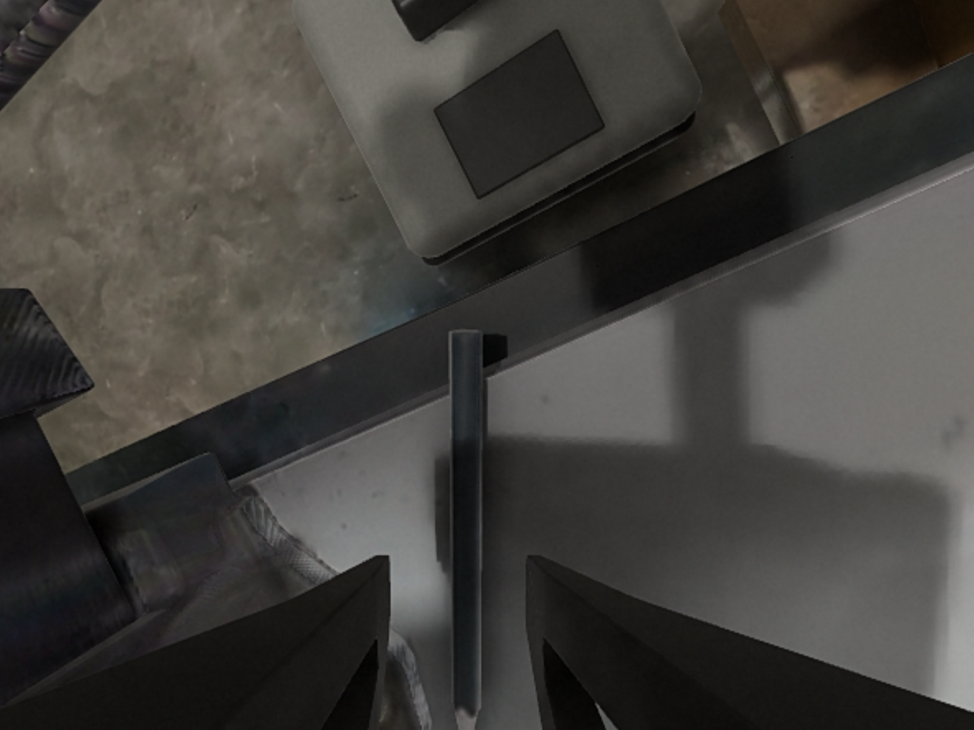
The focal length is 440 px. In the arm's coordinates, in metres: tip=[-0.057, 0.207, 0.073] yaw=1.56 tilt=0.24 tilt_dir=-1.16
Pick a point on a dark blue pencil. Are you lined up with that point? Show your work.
Dark blue pencil: at (468, 366)
Spot straight below the gripper: (474, 530)
Gap right in the picture ≈ -0.001 m
Gap up in the picture ≈ 0.039 m
Picture right, in the arm's axes = (cos(yaw), sin(yaw)) = (cos(1.56), sin(1.56)) = (0.011, 1.000)
Picture up, in the arm's axes = (-sin(yaw), cos(yaw)) = (-1.000, 0.011)
Move = gap right × picture right + gap up × picture up = -0.001 × (0.011, 1.000) + 0.039 × (-1.000, 0.011) = (-0.039, -0.001) m
Target = tip + move = (-0.057, 0.207) + (-0.039, -0.001) = (-0.096, 0.206) m
Length of the move = √((-0.039)² + (-0.001)²) = 0.039 m
Lined up (within 0.02 m)? 0.039 ≥ 0.02, so no
